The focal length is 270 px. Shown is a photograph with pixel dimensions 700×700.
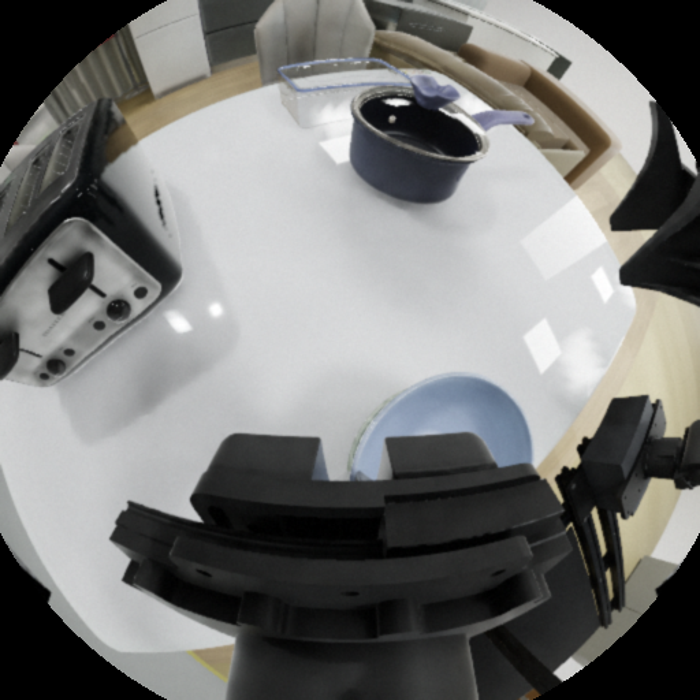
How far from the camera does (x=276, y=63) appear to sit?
632mm

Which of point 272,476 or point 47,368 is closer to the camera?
point 272,476

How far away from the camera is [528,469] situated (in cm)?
3.6

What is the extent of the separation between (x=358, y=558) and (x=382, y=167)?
12.59 inches

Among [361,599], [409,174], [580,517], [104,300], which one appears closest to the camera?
[361,599]

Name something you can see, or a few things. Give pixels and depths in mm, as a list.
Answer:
- clear plastic food container (302, 108): 271 mm
- dark blue saucepan (414, 170): 237 mm
- cookware (398, 119): 204 mm

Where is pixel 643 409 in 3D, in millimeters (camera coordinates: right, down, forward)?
(444, 90, 231)

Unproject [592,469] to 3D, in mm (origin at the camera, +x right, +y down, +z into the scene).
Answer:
(367, 181, 266)

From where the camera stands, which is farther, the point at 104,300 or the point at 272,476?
the point at 104,300

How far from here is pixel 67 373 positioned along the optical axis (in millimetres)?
190

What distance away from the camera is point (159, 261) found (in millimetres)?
189

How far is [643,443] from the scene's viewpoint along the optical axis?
21.6 centimetres

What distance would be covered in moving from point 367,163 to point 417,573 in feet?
1.10

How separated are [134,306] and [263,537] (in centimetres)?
26.8

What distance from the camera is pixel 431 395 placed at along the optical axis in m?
0.19

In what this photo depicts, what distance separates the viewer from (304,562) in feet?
0.08

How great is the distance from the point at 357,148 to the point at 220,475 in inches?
13.15

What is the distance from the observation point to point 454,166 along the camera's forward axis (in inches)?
8.95
